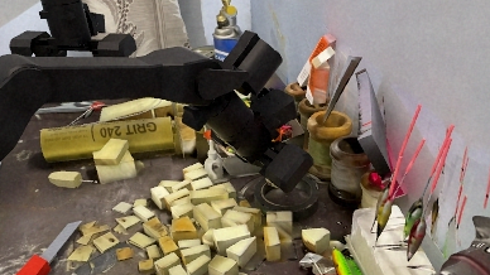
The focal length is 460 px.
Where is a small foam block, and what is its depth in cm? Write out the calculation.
Location: (227, 221)
Edge pixels: (222, 217), (253, 224)
Apparent span = √((253 − 222)² + (224 − 217)²) = 32 px
True span ≈ 4.9 cm
Distance from the camera = focal length × true span ÷ apparent span = 460 × 4.9 ÷ 32 = 70.4 cm
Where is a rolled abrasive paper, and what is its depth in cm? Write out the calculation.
Location: (158, 128)
Edge pixels: (41, 146), (172, 131)
Apparent span = √((172 − 41)² + (146 − 131)²) = 132 px
True span ≈ 23.4 cm
Distance from the camera = focal length × true span ÷ apparent span = 460 × 23.4 ÷ 132 = 81.5 cm
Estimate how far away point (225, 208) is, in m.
0.729
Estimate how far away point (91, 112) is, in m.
1.031
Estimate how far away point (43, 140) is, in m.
0.837
